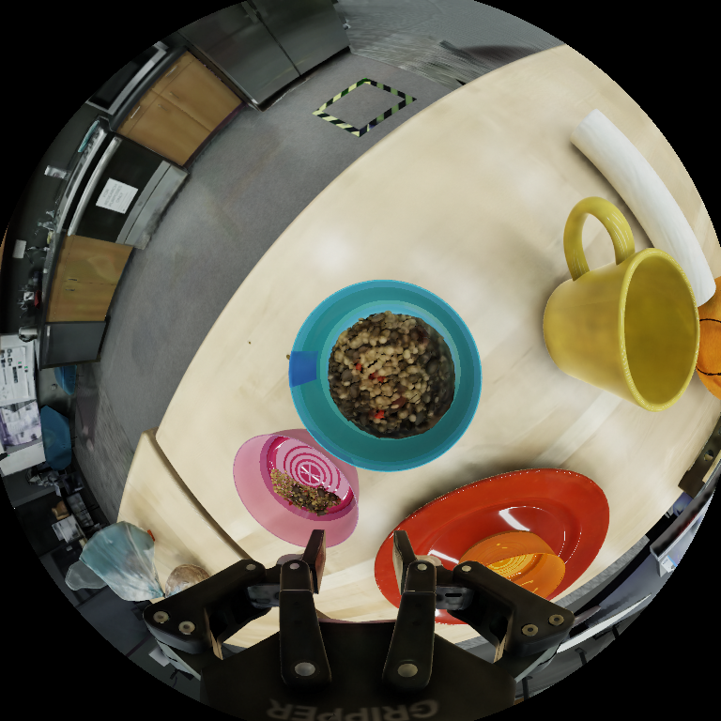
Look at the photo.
The z-distance from the camera to the pink bowl near (264, 499) is 0.22 m.
A straight line from the yellow mug near (630, 330) to the pink bowl near (264, 499) would be 0.36 m long.
Along the camera's viewing axis, the blue bowl near (353, 308) is 0.18 m out.
Depth-wise, of the yellow mug near (630, 330) and the spot at pixel (356, 117), the nearer is the yellow mug near (630, 330).
Between the blue bowl near (353, 308) and the spot at pixel (537, 394), the distance is 0.16 m.
Comparing how far the spot at pixel (529, 416) and the spot at pixel (400, 103) are from the camera, the farther is the spot at pixel (400, 103).
Along the optical axis, the spot at pixel (218, 542) lies beyond the spot at pixel (458, 555) by 0.09 m.
